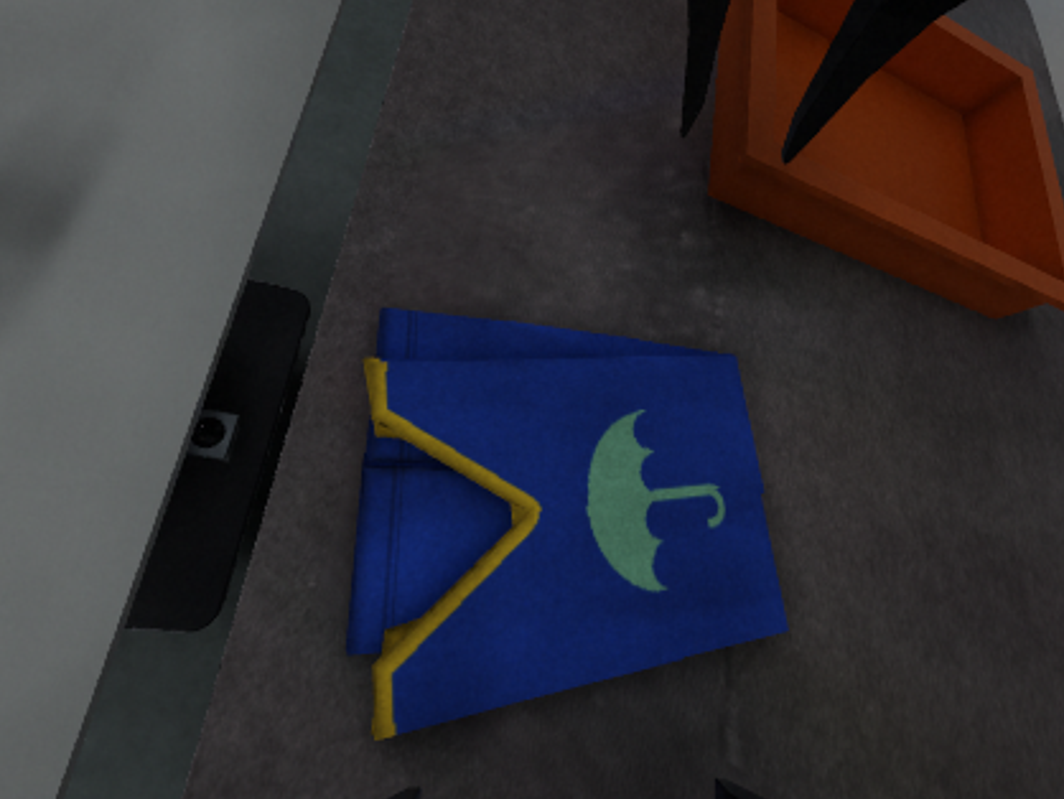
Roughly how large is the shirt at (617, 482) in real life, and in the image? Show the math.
Real span ≈ 23.6 cm
Endpoints: (356, 528), (758, 458)
Apparent span = sqrt((758 - 356)^2 + (528 - 458)^2) = 408 px
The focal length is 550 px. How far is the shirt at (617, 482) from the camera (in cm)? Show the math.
Distance = focal length * real span / apparent span = 550 * 23.6 / 408 = 31.8 cm
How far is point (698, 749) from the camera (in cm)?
29.5
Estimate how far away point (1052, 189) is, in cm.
50.1
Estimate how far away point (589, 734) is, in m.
0.277
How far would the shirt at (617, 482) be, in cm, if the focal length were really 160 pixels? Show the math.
Distance = focal length * real span / apparent span = 160 * 23.6 / 408 = 9.3 cm
